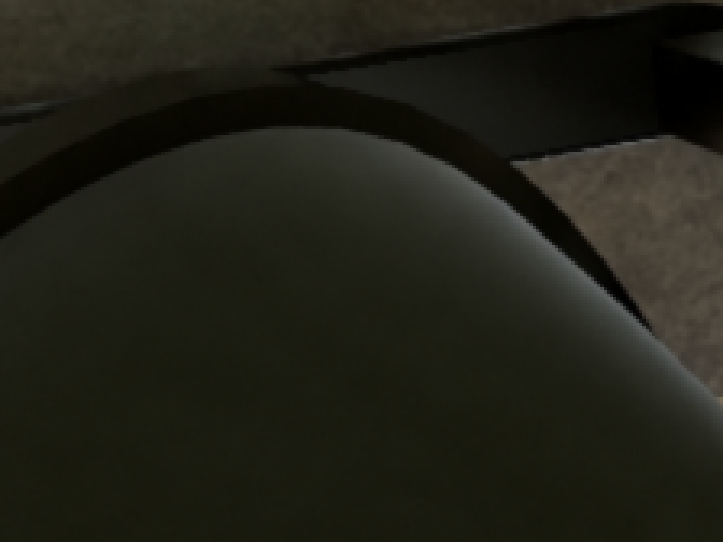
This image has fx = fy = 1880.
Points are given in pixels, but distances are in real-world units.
**Give an estimate of the distance between the spot at pixel column 395, row 359 and the spot at pixel column 324, row 146. Tell me briefly.**
About 34 millimeters apart.

**Give an estimate of the distance between the spot at pixel column 343, row 446 and the spot at pixel column 702, row 204. Tell me briefly.**
About 1102 millimeters apart.

**Give an estimate of the distance between the spot at pixel column 398, row 285 and the spot at pixel column 159, row 379. Tell me briefly.**
About 19 millimeters apart.

**The spot at pixel column 702, row 204 and the spot at pixel column 324, row 146: which of them is farther from the lens? Tell me briefly.**
The spot at pixel column 702, row 204 lies farther out.

**I want to know how far the spot at pixel column 398, row 285 is from the camera. Answer in a sentence.**
The camera is 136 millimeters from the spot at pixel column 398, row 285.

**checking depth order, the spot at pixel column 637, row 75 or the spot at pixel column 159, row 379 nearer the camera? Tell me briefly.**
The spot at pixel column 159, row 379 sits closer.

